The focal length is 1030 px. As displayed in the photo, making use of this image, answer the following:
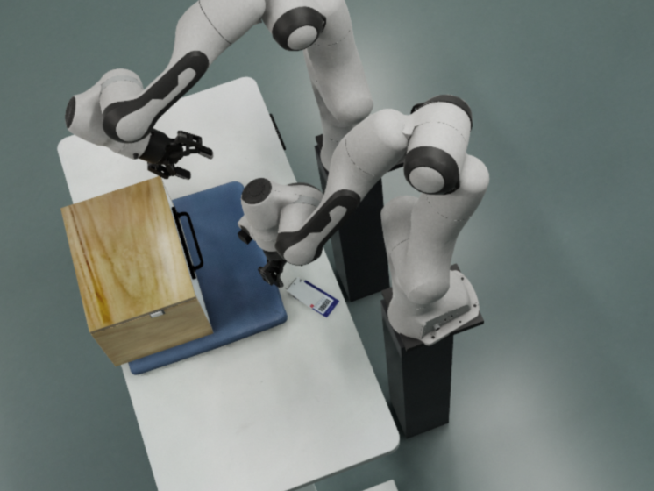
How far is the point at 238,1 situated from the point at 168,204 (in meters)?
0.578

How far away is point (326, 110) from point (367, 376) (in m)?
0.662

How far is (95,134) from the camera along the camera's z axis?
221.5cm

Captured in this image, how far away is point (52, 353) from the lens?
339.4 centimetres

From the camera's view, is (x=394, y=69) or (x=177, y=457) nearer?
(x=177, y=457)

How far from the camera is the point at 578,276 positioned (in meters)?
3.357

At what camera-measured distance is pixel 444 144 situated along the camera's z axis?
6.304 ft

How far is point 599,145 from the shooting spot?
11.772 feet

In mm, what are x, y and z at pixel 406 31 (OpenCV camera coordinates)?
(298, -805, 3898)

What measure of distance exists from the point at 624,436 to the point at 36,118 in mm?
2362

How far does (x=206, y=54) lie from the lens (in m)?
2.121

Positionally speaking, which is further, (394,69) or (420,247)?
(394,69)

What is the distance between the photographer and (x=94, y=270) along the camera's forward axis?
240.2cm

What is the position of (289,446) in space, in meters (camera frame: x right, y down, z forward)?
(-0.088, 0.473, 2.416)

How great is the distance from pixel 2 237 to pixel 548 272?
73.99 inches

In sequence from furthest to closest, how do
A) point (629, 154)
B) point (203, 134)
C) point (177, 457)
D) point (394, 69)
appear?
point (394, 69) > point (629, 154) > point (203, 134) > point (177, 457)

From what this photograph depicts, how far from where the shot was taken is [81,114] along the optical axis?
7.175 ft
